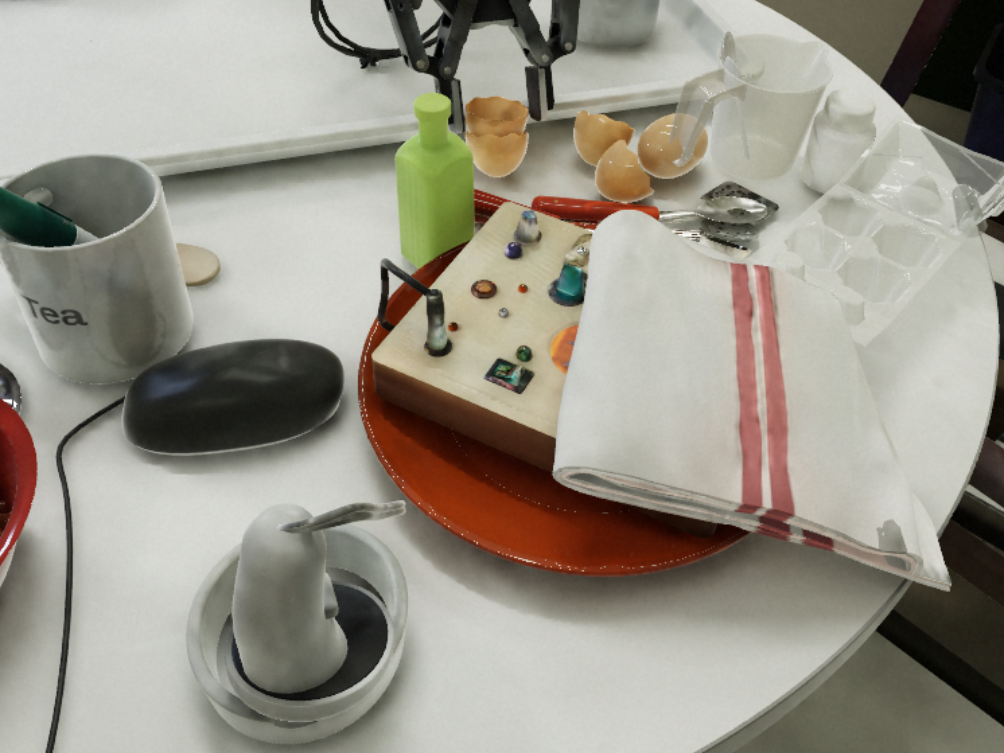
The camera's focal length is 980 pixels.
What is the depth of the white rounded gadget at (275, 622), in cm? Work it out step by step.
Real span ~ 9.1 cm
Edges: (187, 624), (406, 620)
Span in the image = sqrt((406 - 187)**2 + (624 - 620)**2) = 219 px
Distance from the camera = focal length * real span / span in the image = 980 * 9.1 / 219 = 40.7 cm
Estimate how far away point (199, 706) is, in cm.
41.6
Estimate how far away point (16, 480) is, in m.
0.43
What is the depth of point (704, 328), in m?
0.51
